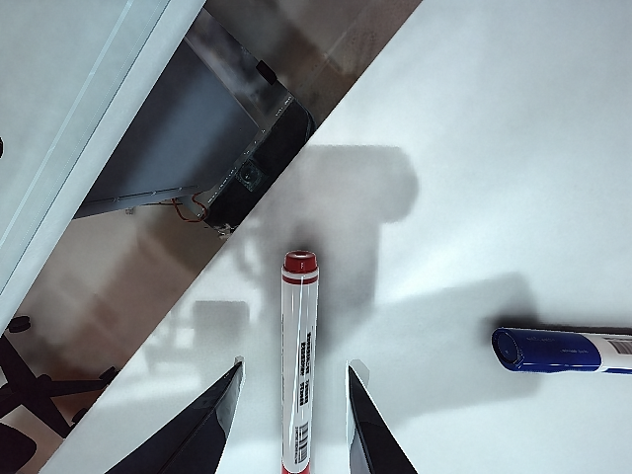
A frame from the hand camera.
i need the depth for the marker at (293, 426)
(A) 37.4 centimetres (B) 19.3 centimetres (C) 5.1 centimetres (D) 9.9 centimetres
D
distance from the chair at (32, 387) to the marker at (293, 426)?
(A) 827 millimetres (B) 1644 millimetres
B
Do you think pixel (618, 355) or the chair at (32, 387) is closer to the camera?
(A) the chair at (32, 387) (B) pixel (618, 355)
B
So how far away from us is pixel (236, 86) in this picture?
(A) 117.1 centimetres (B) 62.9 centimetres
B
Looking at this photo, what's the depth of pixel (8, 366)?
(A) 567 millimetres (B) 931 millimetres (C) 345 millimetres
B
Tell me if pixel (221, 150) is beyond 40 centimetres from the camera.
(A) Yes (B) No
A
